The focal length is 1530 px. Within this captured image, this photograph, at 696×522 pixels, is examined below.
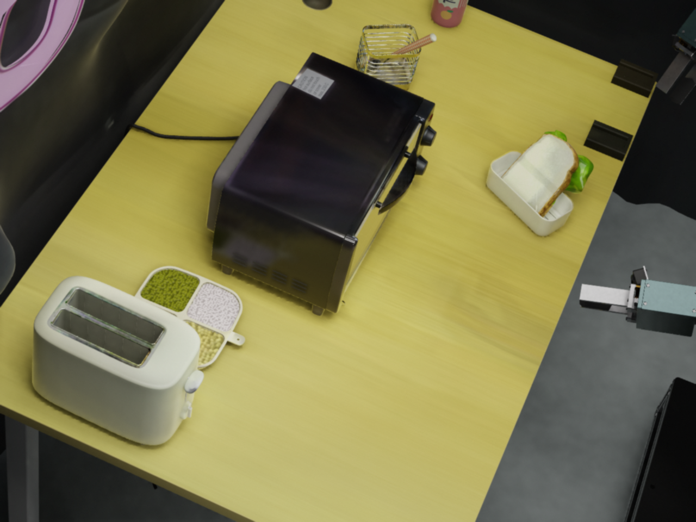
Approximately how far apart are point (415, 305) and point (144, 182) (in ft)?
1.64

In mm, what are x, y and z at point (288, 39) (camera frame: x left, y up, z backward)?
(110, 410, -2825)

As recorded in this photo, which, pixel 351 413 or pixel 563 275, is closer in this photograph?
pixel 351 413

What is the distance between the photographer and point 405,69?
2.74 m

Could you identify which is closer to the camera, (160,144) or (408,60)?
(160,144)

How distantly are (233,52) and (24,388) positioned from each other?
804 millimetres

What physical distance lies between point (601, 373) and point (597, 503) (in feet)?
1.09

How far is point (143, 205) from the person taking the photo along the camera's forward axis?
2.54 meters

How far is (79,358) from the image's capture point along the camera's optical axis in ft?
7.02

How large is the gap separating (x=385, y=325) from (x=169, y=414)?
433 millimetres

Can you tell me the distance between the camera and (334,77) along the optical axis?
2.50 meters

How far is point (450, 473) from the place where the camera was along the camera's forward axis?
2315 mm

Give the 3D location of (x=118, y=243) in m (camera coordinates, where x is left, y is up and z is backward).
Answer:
(0.373, 0.028, -2.479)

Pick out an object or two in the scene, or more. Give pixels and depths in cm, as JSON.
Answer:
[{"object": "black toaster oven", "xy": [346, 157], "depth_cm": 239.2}, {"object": "white rectangular container", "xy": [554, 216], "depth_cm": 265.9}, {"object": "wire utensil basket", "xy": [401, 79], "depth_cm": 280.3}]

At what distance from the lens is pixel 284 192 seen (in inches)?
91.66

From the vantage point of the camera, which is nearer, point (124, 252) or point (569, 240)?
point (124, 252)

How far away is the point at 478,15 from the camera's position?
9.667ft

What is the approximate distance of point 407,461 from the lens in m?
2.32
